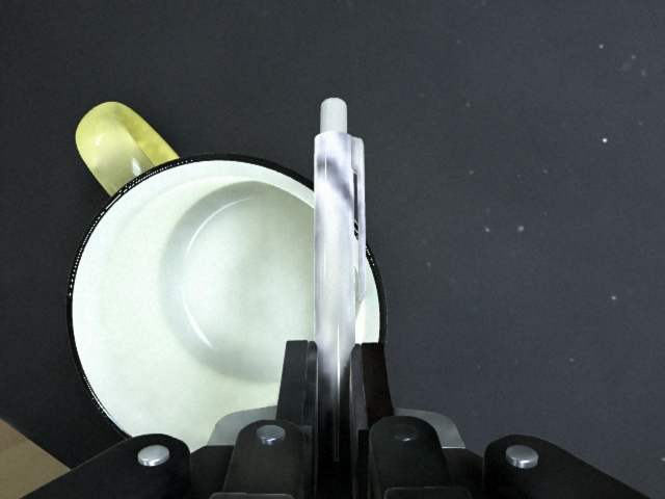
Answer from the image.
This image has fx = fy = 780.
(1) Which is at a greater distance from the camera, the spot at pixel x=544, y=169 or the spot at pixel x=356, y=449?
A) the spot at pixel x=544, y=169
B) the spot at pixel x=356, y=449
Solution: A
(2) Who is nearer to the camera, the spot at pixel x=331, y=427 or the spot at pixel x=187, y=46?
A) the spot at pixel x=187, y=46
B) the spot at pixel x=331, y=427
Solution: B
(3) depth of the spot at pixel x=570, y=384
A) 0.31m
B) 0.61m
Solution: A
(4) If you measured straight from the spot at pixel x=570, y=384 to the spot at pixel x=614, y=146 with a ruler, what would you get?
A) 0.05m
B) 0.09m
C) 0.02m
D) 0.01m
Solution: B
